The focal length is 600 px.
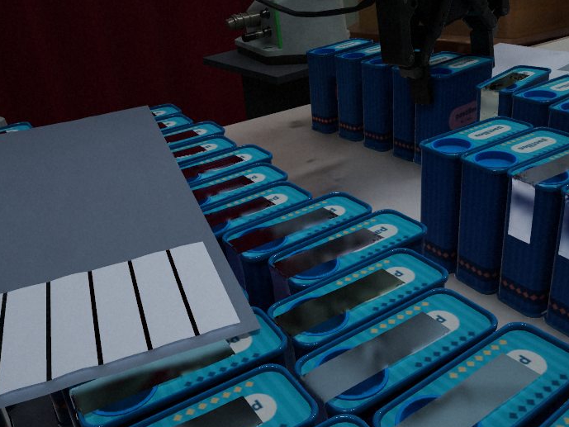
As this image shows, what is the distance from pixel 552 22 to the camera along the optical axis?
4.642 ft

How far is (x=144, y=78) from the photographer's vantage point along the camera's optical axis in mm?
2330

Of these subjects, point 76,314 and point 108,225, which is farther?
point 108,225

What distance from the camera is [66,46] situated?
215.4 centimetres

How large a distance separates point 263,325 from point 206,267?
5.1cm

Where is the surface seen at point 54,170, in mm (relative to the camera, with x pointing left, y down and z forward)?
(159, -30, 414)

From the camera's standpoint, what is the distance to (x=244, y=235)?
317mm

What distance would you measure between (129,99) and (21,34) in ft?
1.58

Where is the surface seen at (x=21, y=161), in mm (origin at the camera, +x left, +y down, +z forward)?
(192, -38, 437)

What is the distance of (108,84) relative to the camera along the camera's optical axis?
7.303ft

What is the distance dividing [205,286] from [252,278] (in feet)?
0.12

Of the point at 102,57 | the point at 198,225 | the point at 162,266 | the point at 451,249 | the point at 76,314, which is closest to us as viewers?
the point at 76,314

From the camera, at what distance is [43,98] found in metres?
2.10

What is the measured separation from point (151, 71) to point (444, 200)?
208.1 cm

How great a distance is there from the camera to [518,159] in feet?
1.23

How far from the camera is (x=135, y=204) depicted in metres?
0.36

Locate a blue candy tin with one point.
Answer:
[484, 278]

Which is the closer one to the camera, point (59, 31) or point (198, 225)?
point (198, 225)
